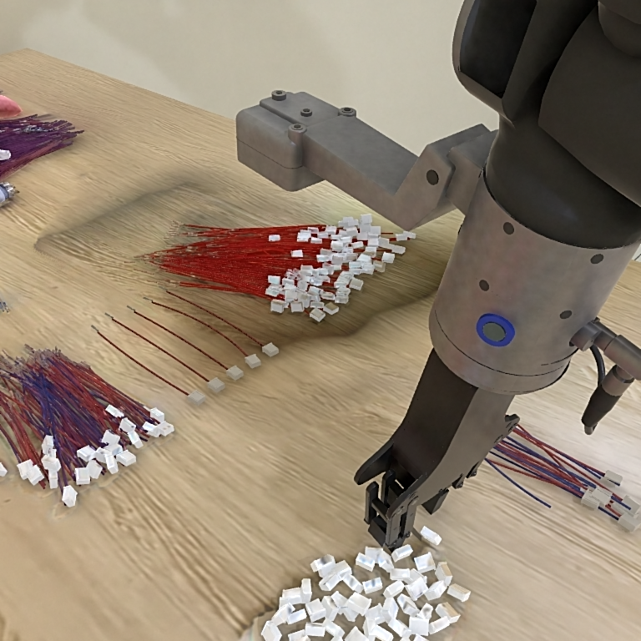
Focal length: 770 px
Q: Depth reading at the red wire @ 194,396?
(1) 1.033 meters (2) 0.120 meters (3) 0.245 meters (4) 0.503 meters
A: 4
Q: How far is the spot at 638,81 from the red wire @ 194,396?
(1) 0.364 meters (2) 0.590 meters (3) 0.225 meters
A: 1
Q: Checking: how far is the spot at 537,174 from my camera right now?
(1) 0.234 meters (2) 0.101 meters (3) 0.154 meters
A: 1
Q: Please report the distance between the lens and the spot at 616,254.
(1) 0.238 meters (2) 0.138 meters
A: 1
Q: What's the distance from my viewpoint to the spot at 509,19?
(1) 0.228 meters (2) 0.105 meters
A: 1
